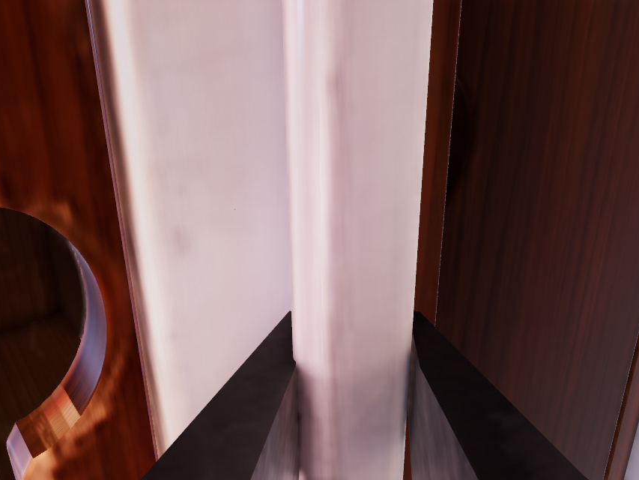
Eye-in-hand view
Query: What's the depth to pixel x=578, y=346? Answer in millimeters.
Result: 230 mm
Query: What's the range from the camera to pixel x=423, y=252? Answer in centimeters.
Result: 14.8 cm
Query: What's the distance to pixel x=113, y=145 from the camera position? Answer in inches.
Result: 4.0 in
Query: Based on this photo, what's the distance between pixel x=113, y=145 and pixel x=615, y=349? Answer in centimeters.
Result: 19.0 cm
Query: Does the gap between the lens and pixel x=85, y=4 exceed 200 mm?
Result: nope
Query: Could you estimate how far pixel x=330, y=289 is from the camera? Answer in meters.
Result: 0.084 m
